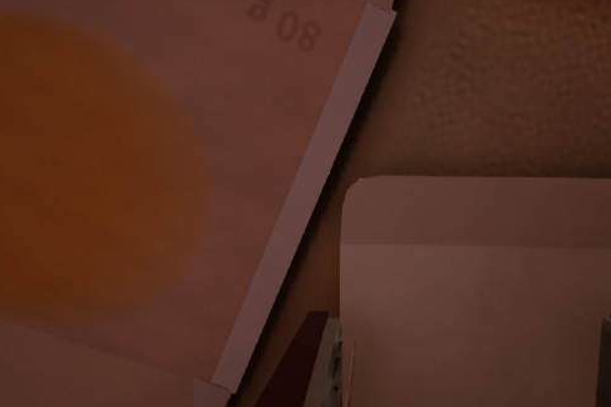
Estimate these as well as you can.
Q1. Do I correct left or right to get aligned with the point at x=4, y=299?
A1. left

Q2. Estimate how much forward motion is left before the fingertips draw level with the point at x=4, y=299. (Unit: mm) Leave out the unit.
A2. 9

